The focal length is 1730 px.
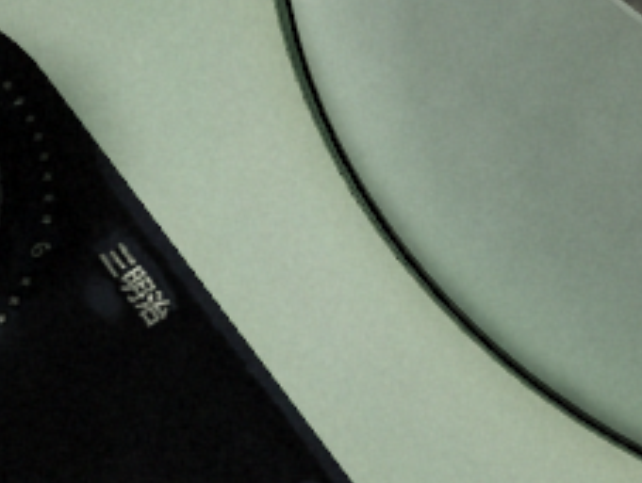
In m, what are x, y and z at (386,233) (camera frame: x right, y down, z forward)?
(0.007, -0.001, 0.192)

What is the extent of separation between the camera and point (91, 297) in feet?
0.602

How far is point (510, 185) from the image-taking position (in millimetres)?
146

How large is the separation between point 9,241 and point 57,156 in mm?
11

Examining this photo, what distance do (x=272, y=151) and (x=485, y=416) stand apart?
3.7 cm

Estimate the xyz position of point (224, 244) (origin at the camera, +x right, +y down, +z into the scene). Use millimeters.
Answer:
(-10, 0, 186)

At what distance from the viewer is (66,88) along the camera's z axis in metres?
0.192

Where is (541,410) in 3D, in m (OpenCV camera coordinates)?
(0.023, 0.018, 0.180)

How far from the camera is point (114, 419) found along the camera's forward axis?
0.179m

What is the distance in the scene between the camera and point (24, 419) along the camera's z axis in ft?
0.587

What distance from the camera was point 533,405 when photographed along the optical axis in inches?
7.10

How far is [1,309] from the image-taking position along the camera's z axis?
183 millimetres

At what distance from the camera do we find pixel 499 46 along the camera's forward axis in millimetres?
127

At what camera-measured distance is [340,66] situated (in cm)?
17.3

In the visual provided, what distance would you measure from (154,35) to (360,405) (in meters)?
0.049
